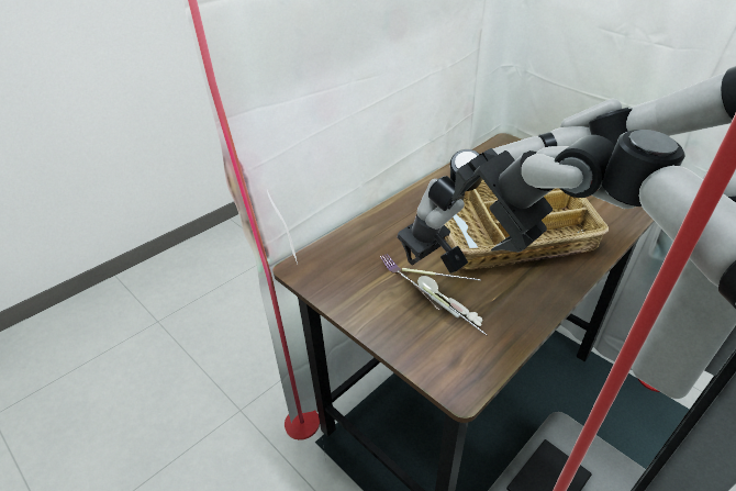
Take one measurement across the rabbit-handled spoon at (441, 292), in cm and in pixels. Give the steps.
Physical span ≈ 18.2 cm
Opposite edges: (418, 277), (482, 320)
Span in the image = √((482 - 418)² + (320 - 277)²) = 77 px
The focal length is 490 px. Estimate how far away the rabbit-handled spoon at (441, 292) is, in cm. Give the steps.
Distance = focal length · physical span / span in the image = 490 · 18.2 / 77 = 115.8 cm
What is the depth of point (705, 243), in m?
0.415
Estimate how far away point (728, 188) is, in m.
0.602
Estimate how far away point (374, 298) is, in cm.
111.4
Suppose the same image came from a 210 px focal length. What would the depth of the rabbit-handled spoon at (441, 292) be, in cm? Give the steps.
Distance = focal length · physical span / span in the image = 210 · 18.2 / 77 = 49.6 cm
